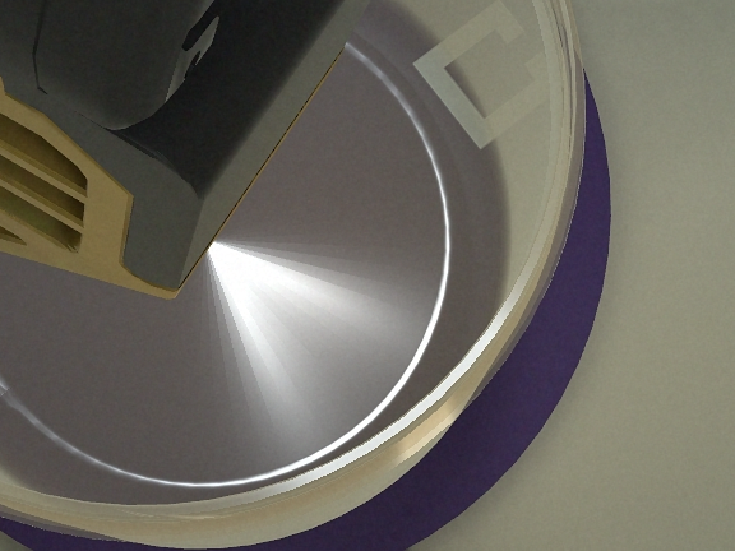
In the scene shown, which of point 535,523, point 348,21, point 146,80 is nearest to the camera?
point 146,80

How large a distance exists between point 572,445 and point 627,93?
0.055 m

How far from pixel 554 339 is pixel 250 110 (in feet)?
0.559

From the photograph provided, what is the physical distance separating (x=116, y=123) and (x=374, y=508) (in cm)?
17.9

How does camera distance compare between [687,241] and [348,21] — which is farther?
[687,241]

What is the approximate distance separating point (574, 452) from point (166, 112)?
181 mm

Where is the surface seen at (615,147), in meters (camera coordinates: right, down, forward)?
(0.038, -0.020, 0.356)

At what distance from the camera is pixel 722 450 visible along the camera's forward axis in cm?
35.0

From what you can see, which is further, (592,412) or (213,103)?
(592,412)

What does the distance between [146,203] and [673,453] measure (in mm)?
175

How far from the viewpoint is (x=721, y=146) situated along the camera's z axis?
0.357 metres

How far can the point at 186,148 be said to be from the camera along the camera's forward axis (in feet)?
0.587

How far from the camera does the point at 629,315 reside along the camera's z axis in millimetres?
353

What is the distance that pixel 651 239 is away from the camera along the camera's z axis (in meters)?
0.354

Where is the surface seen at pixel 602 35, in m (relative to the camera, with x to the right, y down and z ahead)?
(0.036, -0.037, 0.359)

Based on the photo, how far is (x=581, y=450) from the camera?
1.148 ft

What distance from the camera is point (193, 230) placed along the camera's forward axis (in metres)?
0.191

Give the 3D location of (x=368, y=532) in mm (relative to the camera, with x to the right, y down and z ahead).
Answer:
(0, 38, 345)

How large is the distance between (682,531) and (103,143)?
187 mm

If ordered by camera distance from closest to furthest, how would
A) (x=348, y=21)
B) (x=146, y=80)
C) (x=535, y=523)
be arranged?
(x=146, y=80)
(x=348, y=21)
(x=535, y=523)

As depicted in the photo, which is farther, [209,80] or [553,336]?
[553,336]

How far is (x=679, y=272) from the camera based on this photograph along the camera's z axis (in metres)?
0.354

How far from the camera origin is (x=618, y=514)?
34.9 centimetres
